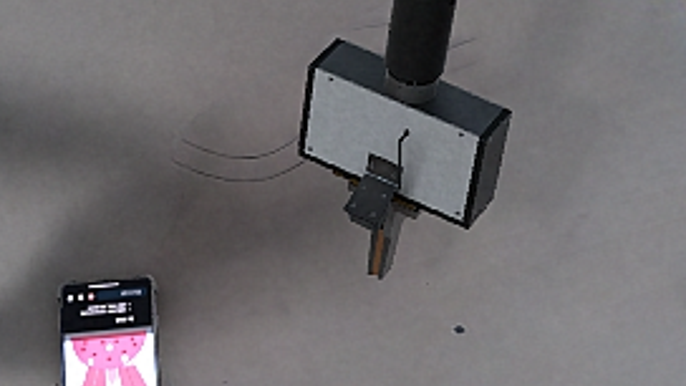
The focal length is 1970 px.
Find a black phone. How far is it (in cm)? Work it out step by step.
Position in the image: (104, 334)
Edges: (61, 378), (158, 372)
Span in pixels = √((158 − 61)² + (378 − 372)²) = 97 px
Real span ≈ 7.7 cm
Distance = focal length × real span ÷ span in pixels = 1970 × 7.7 ÷ 97 = 156.4 cm
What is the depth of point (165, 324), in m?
1.623
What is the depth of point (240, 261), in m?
1.661
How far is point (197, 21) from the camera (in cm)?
180.2
